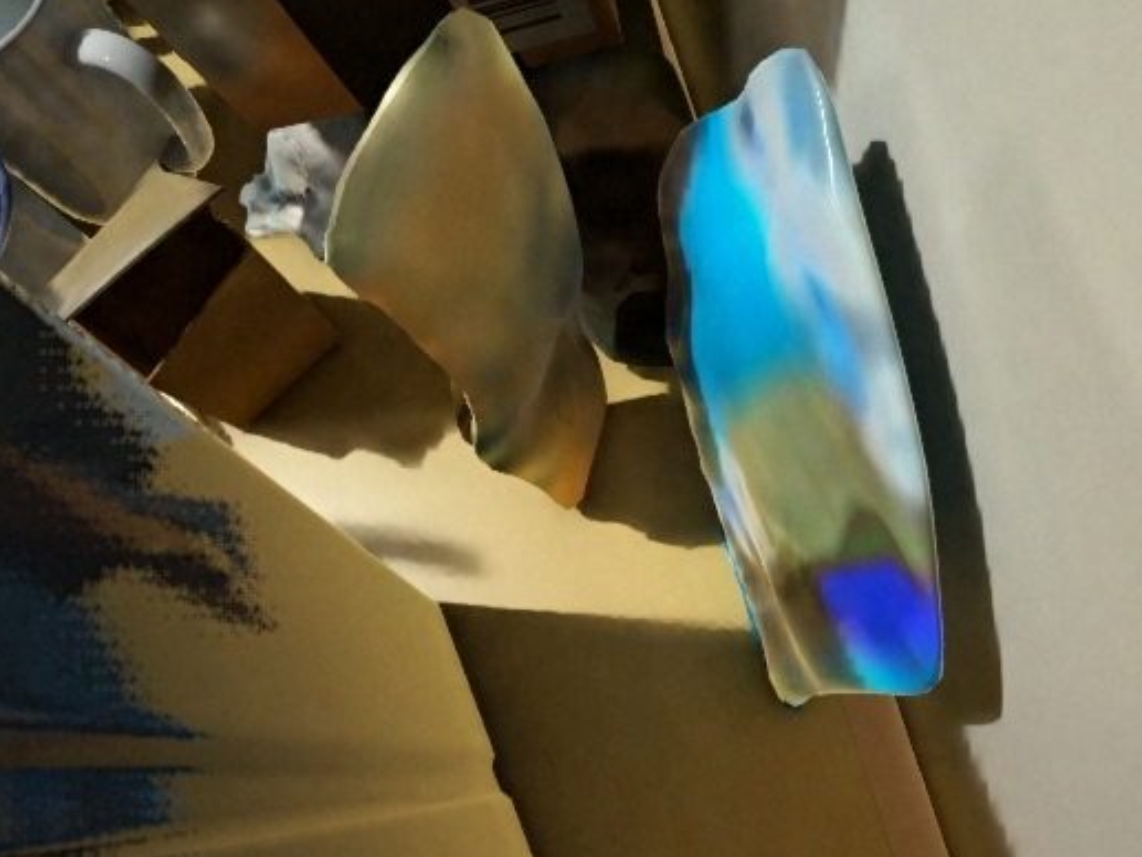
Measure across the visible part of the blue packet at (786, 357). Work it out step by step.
Actual size: about 17.7 cm
Endpoints: (720, 108), (877, 693)
Size in the image = sqrt((877 - 720)^2 + (693 - 108)^2) = 606 px
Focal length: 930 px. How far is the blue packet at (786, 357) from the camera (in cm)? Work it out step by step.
Distance from the camera = focal length * actual size / size in the image = 930 * 17.7 / 606 = 27.2 cm
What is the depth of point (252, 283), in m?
0.387
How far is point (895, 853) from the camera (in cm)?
41.5
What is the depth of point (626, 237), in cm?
38.2
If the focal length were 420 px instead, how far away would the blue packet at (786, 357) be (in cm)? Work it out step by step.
Distance from the camera = focal length * actual size / size in the image = 420 * 17.7 / 606 = 12.3 cm
